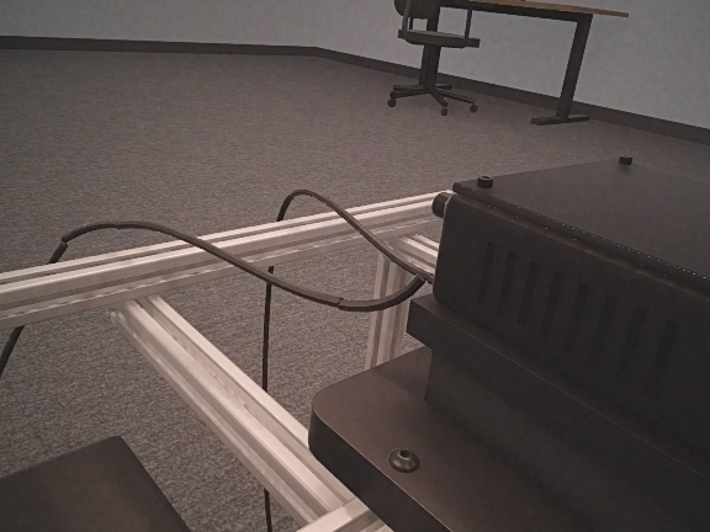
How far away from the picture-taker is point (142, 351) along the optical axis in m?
0.30

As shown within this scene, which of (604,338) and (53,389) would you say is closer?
(604,338)

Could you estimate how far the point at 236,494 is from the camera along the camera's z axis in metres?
0.86

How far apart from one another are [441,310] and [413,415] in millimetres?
35

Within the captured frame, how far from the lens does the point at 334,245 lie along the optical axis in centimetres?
39.1

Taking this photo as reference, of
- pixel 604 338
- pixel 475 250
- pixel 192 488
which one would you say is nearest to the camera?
pixel 604 338

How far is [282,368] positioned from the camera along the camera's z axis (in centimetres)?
115.4

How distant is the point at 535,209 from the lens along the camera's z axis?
153 mm

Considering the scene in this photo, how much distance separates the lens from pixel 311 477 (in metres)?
0.21

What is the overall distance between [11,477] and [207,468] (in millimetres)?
651

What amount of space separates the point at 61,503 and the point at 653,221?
0.27m

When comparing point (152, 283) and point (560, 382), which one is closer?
point (560, 382)

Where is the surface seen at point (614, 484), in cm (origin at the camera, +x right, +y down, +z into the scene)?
(6.2, 5.2, 14.6)

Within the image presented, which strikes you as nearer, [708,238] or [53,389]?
[708,238]

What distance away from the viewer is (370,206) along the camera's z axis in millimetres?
423

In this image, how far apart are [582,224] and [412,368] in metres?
0.09

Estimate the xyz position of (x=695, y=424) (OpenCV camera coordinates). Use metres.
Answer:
(0.071, 0.033, 0.127)

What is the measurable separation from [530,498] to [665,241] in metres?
0.07

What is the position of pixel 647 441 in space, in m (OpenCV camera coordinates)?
(0.064, 0.038, 0.133)

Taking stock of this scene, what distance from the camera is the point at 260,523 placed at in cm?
81.7

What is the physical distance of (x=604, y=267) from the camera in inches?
5.39

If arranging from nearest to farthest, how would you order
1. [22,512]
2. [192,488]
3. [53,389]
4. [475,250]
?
[475,250], [22,512], [192,488], [53,389]

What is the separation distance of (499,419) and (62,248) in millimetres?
247
